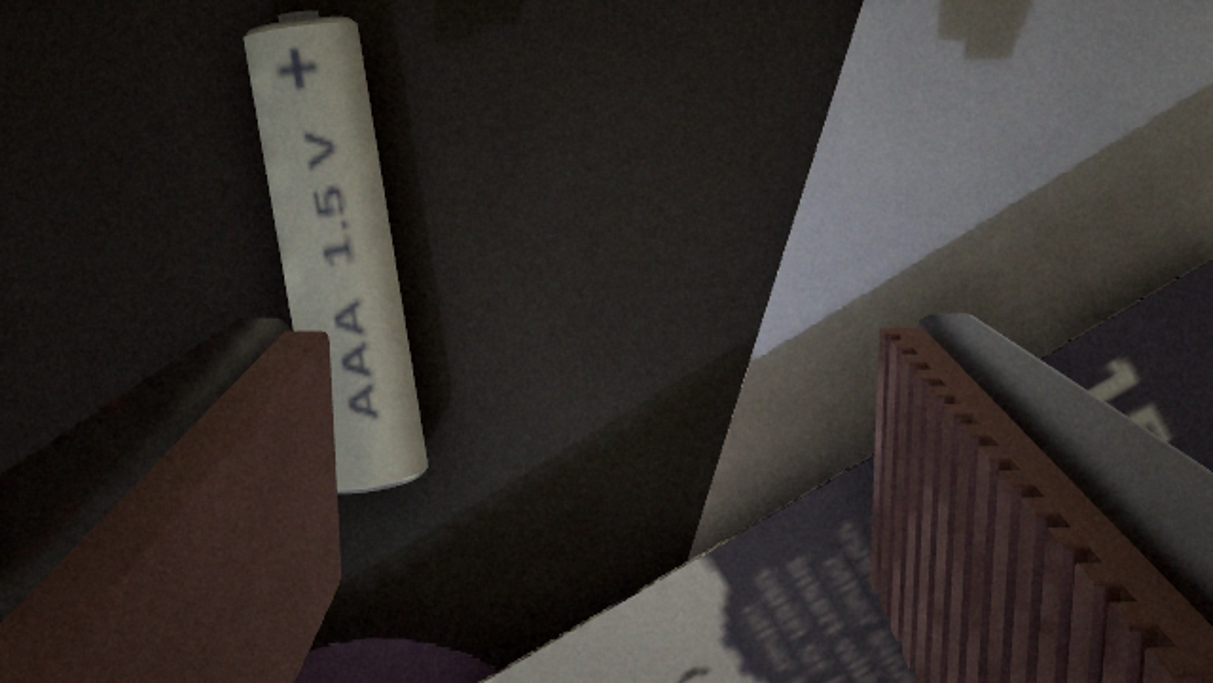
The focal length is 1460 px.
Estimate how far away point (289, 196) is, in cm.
13.2
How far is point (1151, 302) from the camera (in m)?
0.127
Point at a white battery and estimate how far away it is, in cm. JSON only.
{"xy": [376, 363], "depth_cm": 13.4}
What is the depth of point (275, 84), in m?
0.130
